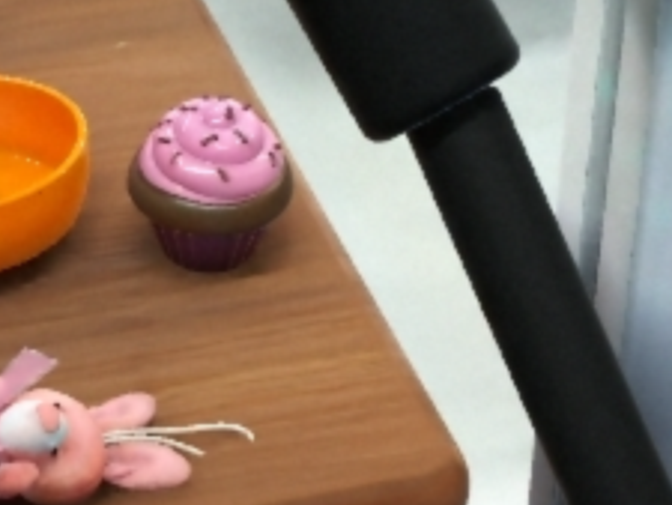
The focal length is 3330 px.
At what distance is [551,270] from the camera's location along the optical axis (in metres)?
0.463

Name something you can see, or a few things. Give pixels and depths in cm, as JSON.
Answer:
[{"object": "pink bunny plush toy", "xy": [64, 449], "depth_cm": 93.2}, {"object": "pink toy cupcake", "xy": [189, 165], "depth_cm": 101.4}]

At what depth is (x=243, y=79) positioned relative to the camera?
1130mm

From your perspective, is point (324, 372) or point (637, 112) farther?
point (324, 372)

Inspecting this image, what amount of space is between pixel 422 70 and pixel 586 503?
0.209ft

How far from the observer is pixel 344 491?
95.9cm

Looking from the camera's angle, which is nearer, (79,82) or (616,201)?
(616,201)

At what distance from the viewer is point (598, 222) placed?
0.635m

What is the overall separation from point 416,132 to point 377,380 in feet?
1.750

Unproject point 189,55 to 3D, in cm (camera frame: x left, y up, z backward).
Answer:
(5.0, 6.7, -113.9)

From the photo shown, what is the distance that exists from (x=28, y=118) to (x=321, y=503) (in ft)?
0.622

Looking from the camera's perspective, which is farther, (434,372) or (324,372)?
(434,372)

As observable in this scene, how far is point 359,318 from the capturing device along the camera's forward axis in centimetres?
102.4

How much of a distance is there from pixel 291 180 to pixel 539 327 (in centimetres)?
57.3

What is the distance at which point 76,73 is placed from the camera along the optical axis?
1.127 metres

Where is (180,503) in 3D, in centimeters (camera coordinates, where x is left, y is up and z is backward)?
(4.4, -7.1, -95.1)

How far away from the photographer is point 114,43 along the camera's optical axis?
114.3 centimetres

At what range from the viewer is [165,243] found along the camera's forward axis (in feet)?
3.404
